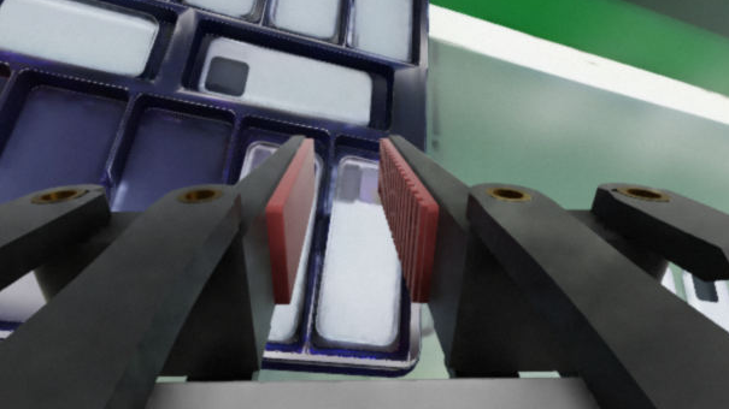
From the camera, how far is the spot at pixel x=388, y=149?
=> 105 millimeters
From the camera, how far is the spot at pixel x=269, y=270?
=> 59 millimeters
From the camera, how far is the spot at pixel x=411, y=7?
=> 313 millimeters
